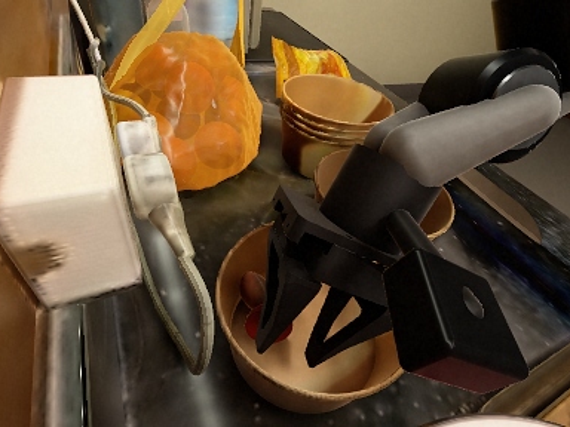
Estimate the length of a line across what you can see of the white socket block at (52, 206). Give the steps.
True size ≈ 12.6 cm
Edge pixels: (24, 77), (74, 305)
Size in pixels = √((74 - 24)² + (305 - 77)²) = 233 px
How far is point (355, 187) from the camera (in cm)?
17.9
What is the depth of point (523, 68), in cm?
15.9
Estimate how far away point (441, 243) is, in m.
0.38
